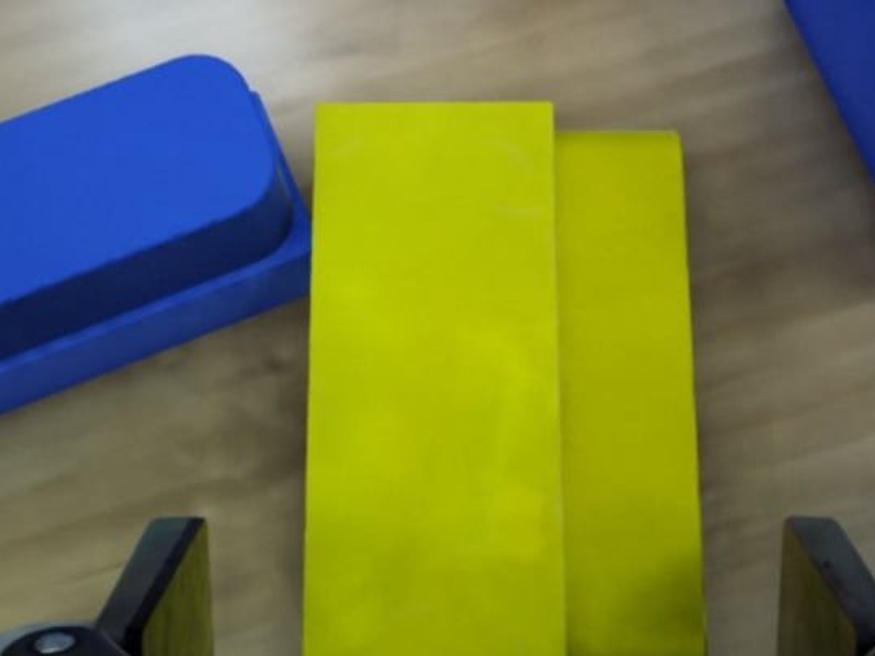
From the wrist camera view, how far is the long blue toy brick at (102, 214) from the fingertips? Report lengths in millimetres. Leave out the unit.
78
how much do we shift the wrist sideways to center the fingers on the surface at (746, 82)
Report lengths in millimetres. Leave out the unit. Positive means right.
47
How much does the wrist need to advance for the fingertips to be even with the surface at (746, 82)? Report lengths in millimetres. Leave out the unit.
73
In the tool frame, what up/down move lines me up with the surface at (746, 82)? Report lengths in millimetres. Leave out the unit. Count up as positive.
66
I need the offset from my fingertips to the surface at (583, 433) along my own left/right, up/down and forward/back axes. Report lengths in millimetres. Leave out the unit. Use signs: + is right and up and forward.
13, 16, 11
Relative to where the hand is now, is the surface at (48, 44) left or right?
left
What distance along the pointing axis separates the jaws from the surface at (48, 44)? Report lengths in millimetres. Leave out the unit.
76
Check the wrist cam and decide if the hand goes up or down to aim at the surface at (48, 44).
up
